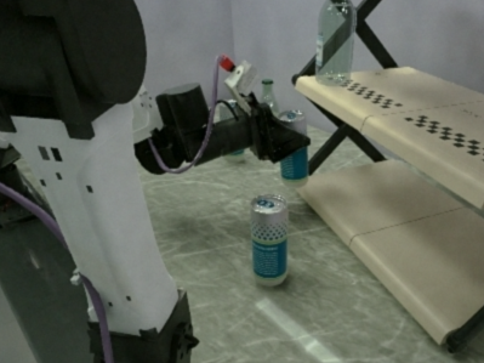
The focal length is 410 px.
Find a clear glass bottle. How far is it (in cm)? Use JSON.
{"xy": [328, 55], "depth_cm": 67.6}
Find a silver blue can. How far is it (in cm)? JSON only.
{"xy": [294, 170], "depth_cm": 76.1}
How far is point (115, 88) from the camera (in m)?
0.229
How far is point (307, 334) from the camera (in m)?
0.555
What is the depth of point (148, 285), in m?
0.338
